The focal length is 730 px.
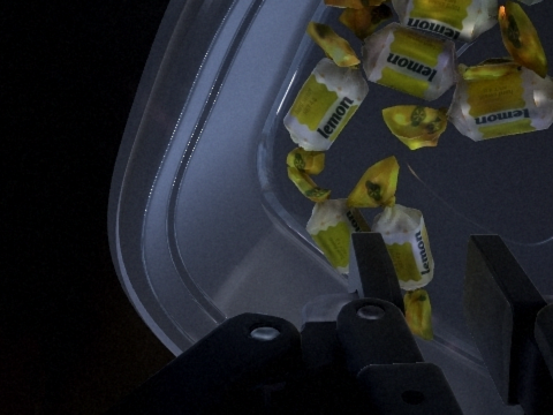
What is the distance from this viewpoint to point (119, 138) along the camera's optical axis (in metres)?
0.238

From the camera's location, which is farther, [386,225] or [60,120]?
[60,120]

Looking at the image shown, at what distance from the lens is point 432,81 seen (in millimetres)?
181

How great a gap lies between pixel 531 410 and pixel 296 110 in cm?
10.1

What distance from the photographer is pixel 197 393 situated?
10.2cm

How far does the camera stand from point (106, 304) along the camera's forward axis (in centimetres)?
27.4

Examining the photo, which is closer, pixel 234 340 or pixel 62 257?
pixel 234 340

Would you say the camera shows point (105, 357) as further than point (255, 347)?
Yes

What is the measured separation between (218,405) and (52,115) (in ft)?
0.538

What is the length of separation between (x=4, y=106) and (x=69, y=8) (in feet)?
0.151

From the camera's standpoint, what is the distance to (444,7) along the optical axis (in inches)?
6.79

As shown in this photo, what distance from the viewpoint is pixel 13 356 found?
0.264 meters

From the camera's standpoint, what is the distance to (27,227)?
0.269 m

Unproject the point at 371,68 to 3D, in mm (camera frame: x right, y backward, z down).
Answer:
(24, -185, -35)

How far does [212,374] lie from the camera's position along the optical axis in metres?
0.107

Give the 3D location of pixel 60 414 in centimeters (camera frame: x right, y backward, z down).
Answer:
(-9.2, -31.3, 8.8)

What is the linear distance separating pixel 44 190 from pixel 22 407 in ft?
0.256
